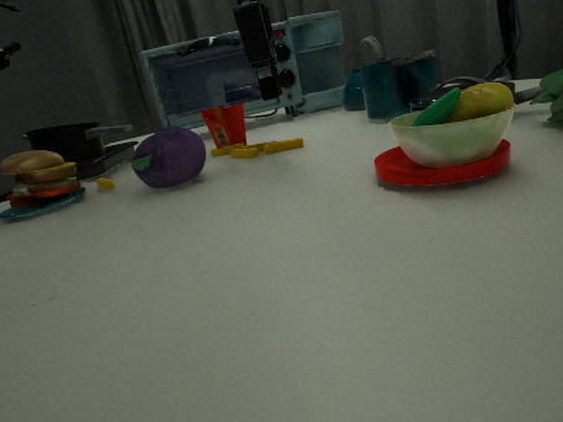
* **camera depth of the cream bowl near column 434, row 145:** 24 cm
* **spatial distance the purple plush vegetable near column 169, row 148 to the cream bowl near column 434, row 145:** 28 cm
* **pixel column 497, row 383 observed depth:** 11 cm
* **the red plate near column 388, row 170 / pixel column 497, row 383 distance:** 18 cm
